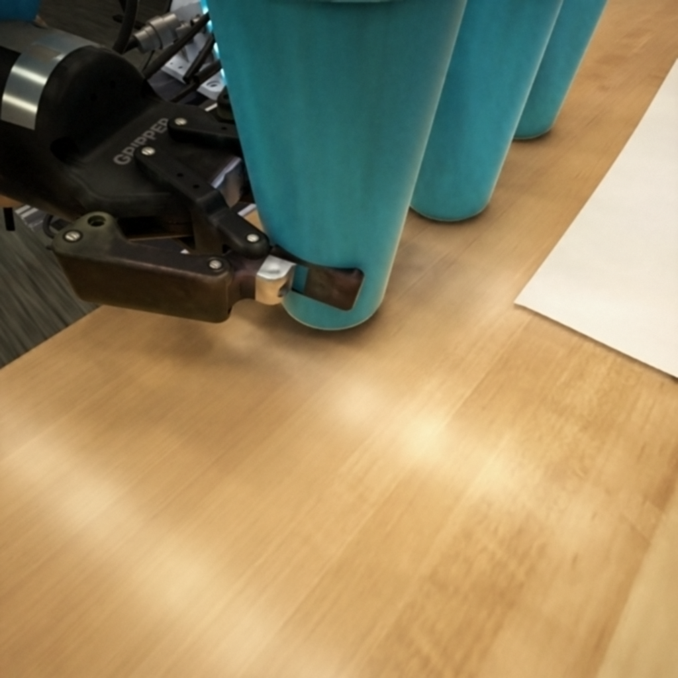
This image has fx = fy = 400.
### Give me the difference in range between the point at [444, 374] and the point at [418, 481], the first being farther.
About 0.029 m.

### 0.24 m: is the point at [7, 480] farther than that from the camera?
No.

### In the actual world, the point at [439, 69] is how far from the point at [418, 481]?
About 0.139 m.

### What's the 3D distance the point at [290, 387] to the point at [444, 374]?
About 0.072 m.

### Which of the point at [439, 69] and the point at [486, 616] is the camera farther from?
The point at [486, 616].

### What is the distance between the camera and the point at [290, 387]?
About 0.188 m.

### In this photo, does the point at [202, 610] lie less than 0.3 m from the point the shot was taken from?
Yes.

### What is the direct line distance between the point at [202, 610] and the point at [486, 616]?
About 0.095 m.

